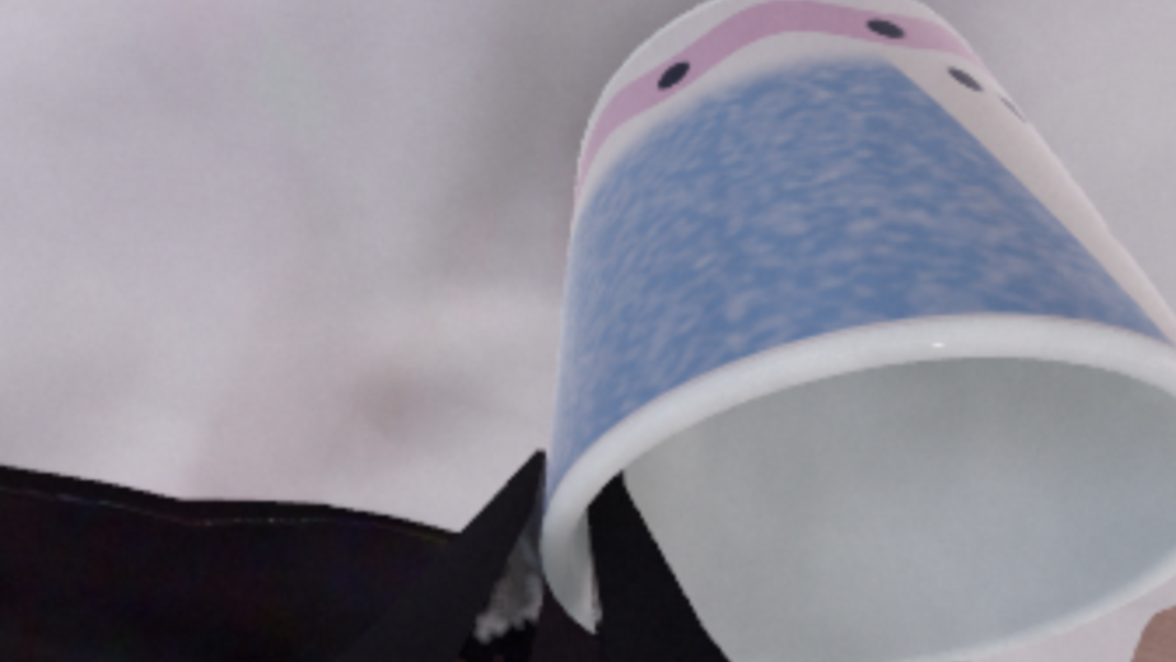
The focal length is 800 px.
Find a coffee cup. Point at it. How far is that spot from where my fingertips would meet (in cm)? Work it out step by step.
Where the fingertips would meet: at (571, 462), depth ≈ 11.2 cm
Coffee cup: at (736, 323), depth ≈ 7.7 cm
Forward = object depth - fingertip depth = 7.7 - 11.2 = -3.5 cm
Right of the fingertips ≈ 1.9 cm
Down from the fingertips ≈ -1.9 cm
Total distance = √(forward² + right² + down²) = √((-3.5)² + 1.9² + (-1.9)²) = 4.4 cm
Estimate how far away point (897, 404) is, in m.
0.152
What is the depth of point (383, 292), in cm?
20.6
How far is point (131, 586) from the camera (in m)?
0.240
